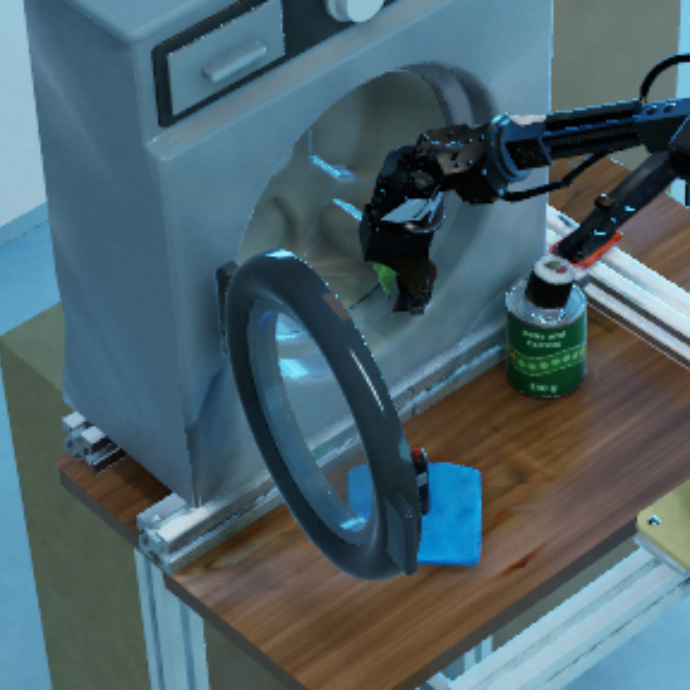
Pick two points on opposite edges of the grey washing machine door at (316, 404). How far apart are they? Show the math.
Physical size: about 24.2 cm
Edges: (250, 256), (393, 577)
Apparent size = sqrt((393 - 250)^2 + (577 - 256)^2) = 351 px
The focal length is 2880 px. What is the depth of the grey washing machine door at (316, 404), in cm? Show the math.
Distance from the camera = focal length * physical size / apparent size = 2880 * 24.2 / 351 = 198.6 cm
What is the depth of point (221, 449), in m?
2.198
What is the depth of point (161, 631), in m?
2.447
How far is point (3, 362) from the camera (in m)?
2.671
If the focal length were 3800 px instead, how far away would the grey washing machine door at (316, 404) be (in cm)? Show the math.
Distance from the camera = focal length * physical size / apparent size = 3800 * 24.2 / 351 = 262.0 cm
